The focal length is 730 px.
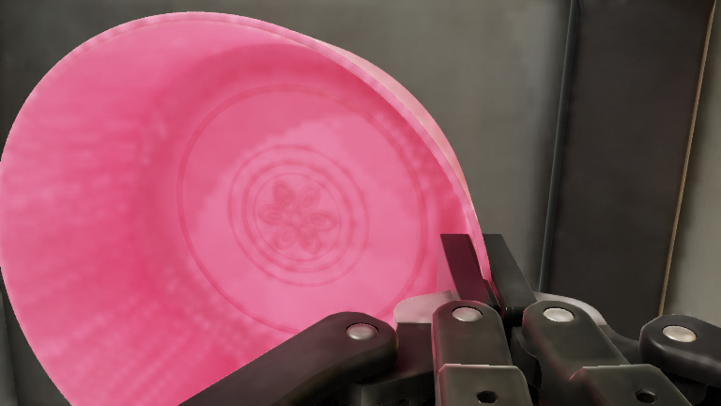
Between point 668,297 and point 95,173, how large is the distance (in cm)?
23.4

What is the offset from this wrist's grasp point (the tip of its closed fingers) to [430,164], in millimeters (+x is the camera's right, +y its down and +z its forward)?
(-7, -26, 16)

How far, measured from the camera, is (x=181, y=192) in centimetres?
21.2

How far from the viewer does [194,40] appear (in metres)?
0.168

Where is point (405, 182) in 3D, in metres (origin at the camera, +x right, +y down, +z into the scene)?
(0.012, -0.005, 0.191)

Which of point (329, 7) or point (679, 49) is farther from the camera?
point (329, 7)

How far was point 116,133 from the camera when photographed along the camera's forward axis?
0.635 feet

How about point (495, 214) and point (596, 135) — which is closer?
point (596, 135)

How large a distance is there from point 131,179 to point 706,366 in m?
0.155

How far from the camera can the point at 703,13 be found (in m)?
0.254

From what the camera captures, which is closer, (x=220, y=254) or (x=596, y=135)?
(x=220, y=254)

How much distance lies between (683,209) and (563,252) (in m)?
0.052

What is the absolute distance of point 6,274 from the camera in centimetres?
17.8

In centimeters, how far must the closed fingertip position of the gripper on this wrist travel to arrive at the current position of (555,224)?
13.0

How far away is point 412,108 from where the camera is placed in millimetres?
147

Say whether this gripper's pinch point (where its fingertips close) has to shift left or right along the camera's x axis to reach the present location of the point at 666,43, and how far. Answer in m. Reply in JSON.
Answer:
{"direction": "right", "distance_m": 0.083}

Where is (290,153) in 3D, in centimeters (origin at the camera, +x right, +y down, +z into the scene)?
(-1.9, -1.3, 19.8)

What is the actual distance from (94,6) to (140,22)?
20.8cm

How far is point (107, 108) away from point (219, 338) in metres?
0.077

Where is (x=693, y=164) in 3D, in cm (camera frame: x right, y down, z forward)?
(13.1, -1.5, 28.9)

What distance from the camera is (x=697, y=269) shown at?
0.300 metres

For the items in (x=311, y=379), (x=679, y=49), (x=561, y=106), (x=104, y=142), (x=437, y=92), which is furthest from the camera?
(x=437, y=92)

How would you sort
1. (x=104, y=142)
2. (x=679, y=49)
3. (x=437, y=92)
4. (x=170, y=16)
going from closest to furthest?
(x=170, y=16)
(x=104, y=142)
(x=679, y=49)
(x=437, y=92)

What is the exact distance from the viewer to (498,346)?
0.115m

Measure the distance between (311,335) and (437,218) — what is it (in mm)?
82

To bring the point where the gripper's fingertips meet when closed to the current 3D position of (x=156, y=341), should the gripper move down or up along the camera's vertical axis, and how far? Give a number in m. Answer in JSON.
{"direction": "down", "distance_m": 0.023}

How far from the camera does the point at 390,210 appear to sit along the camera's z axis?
19.5cm
